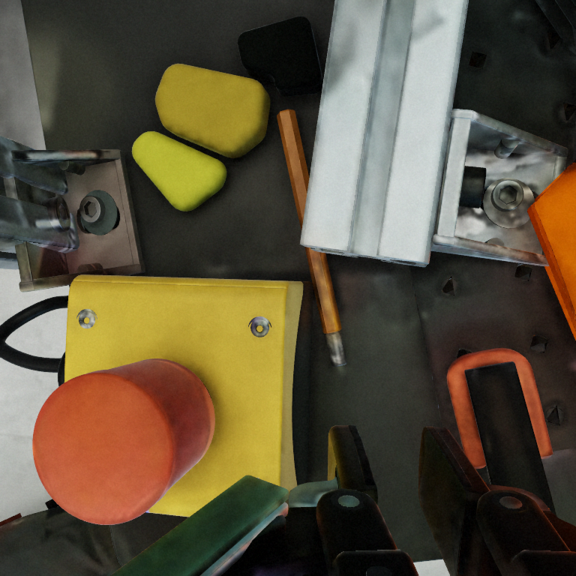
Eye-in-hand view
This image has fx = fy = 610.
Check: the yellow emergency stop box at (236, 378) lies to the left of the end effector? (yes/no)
yes
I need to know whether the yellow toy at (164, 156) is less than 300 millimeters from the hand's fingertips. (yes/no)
yes
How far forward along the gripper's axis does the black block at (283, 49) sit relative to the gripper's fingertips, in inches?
Estimated 3.4 inches.
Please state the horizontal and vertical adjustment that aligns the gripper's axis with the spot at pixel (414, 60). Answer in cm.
Go 1.1 centimeters right and 10.9 centimeters up.
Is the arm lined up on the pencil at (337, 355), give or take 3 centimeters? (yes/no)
yes
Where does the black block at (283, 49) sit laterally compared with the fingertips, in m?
It comes to 0.027 meters left.
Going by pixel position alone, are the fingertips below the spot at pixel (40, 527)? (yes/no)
No.
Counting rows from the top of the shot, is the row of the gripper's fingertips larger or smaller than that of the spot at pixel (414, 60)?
The row number is larger for the gripper's fingertips.
